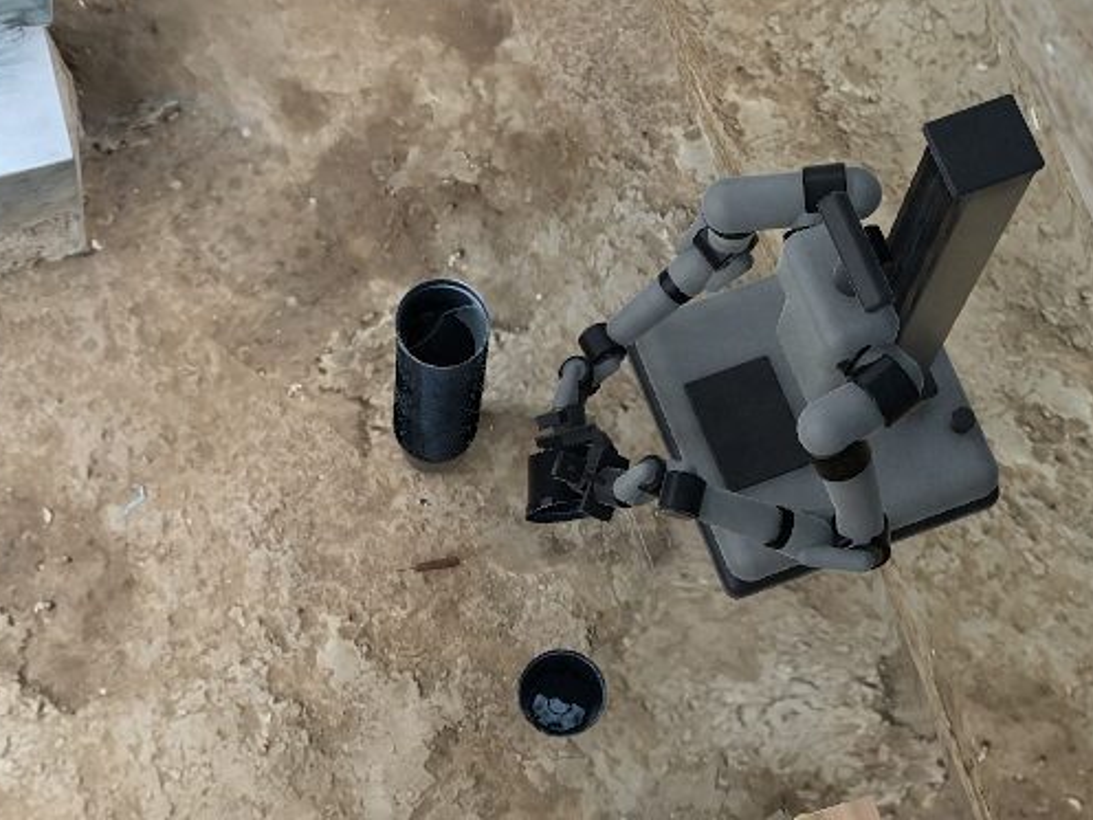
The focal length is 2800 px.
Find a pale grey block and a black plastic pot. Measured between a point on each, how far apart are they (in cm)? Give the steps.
Pale grey block: at (16, 1), depth: about 468.3 cm
Black plastic pot: at (559, 682), depth: about 467.6 cm
Offset in the image plane: about 145.6 cm
Depth offset = 468.3 - 467.6 = 0.7 cm
Total distance = sqrt(offset in the image plane^2 + depth offset^2) = sqrt(145.6^2 + 0.7^2) = 145.6 cm
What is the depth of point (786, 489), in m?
4.560
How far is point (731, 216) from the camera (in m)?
4.080
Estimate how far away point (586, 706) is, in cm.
466.2
